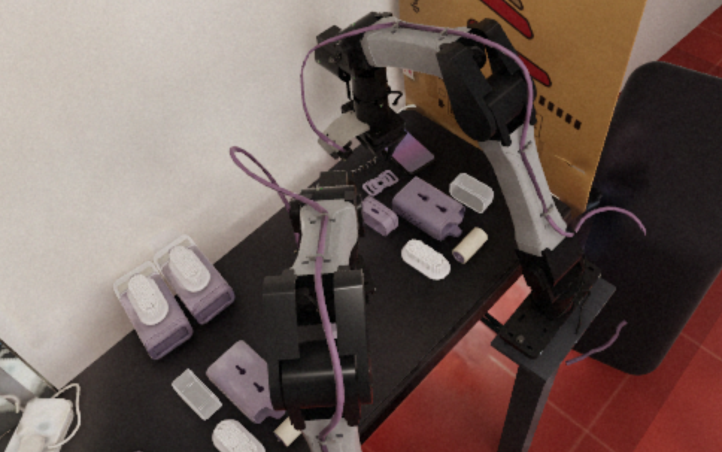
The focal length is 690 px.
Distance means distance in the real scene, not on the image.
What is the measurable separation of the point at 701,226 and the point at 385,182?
611mm

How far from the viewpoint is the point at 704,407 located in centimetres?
171.6

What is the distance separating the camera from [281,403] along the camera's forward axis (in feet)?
2.06

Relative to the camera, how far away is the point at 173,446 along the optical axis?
1032 millimetres

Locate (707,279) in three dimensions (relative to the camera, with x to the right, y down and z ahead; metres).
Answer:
(0.694, 0.108, 1.343)

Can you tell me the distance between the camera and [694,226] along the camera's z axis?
1.29 m

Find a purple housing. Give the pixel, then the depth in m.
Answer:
(246, 391), 1.026 m

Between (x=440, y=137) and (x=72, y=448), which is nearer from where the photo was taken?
(x=72, y=448)

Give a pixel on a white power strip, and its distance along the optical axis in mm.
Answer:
[46,428], 1017 mm

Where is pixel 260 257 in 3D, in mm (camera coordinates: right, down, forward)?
(-176, 55, 1215)

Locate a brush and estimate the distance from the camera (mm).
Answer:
[243, 448], 994 mm

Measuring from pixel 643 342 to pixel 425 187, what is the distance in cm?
74.4

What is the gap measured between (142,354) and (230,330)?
0.467ft

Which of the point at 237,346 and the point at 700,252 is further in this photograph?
the point at 700,252

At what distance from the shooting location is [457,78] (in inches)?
32.54

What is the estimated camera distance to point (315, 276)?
629 mm

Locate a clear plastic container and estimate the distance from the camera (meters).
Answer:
[472,199], 1.250 meters

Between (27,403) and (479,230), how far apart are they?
75.1 centimetres

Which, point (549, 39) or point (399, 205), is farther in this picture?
point (399, 205)

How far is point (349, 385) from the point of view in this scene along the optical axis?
618 millimetres

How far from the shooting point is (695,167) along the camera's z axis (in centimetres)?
136.3
